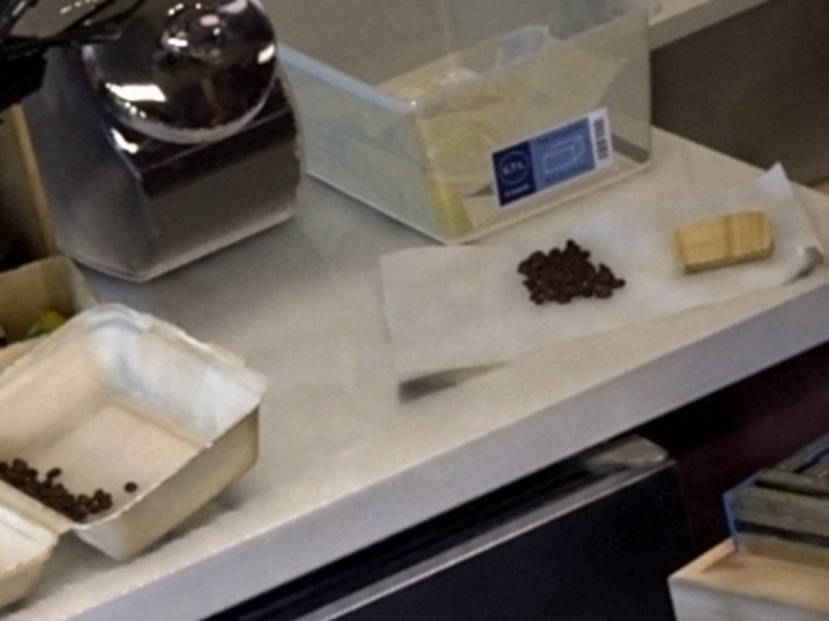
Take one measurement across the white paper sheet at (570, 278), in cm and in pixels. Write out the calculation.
Physical size ≈ 27.4 cm
Edges: (388, 321), (809, 223)
Size in the image = √((809 - 388)² + (321 - 223)²) = 432 px
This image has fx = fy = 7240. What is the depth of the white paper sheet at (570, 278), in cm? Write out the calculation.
Depth = focal length · physical size / size in the image = 7240 · 27.4 / 432 = 459.2 cm
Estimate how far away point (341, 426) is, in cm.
450.1
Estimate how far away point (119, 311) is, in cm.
456.2
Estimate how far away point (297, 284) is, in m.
4.73
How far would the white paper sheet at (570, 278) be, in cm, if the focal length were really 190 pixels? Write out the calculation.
Depth = focal length · physical size / size in the image = 190 · 27.4 / 432 = 12.1 cm
